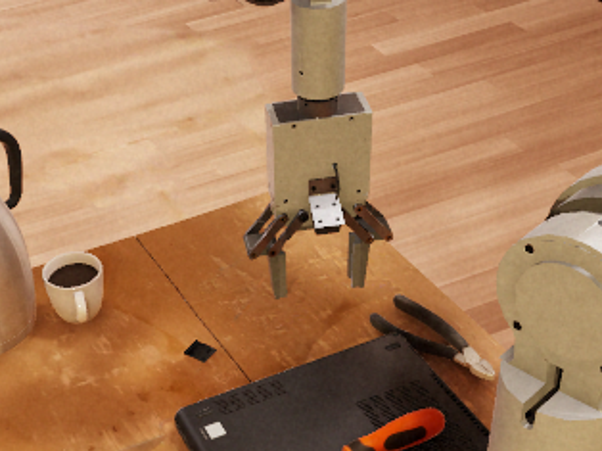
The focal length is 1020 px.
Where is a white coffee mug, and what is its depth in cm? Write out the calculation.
Position in the image: (69, 288)
Edges: (72, 251), (72, 321)
Size in pixels = 321 − 251 = 70 px
Real size ≈ 8.0 cm
Depth = focal length × real size ÷ size in pixels = 1020 × 8.0 ÷ 70 = 116.6 cm
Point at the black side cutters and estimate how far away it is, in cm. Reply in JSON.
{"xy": [434, 348], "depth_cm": 103.6}
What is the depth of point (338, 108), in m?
0.906
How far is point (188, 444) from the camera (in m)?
0.960
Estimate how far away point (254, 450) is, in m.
0.932
